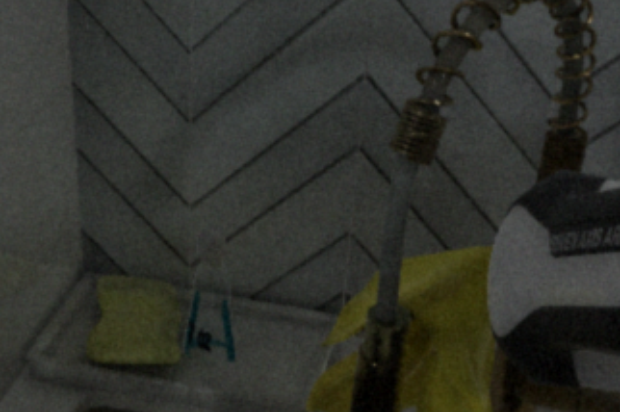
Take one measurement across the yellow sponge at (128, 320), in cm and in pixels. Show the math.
Actual span ≈ 7.1 cm
Opposite edges: (100, 320), (180, 320)
Apparent span = 180 − 100 = 80 px
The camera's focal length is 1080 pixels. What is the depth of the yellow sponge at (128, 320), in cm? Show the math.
Depth = focal length × actual span ÷ apparent span = 1080 × 7.1 ÷ 80 = 95.8 cm
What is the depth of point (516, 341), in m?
0.473
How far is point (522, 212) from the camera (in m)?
0.482
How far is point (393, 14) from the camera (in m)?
0.841
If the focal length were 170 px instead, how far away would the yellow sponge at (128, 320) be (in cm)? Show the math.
Depth = focal length × actual span ÷ apparent span = 170 × 7.1 ÷ 80 = 15.1 cm
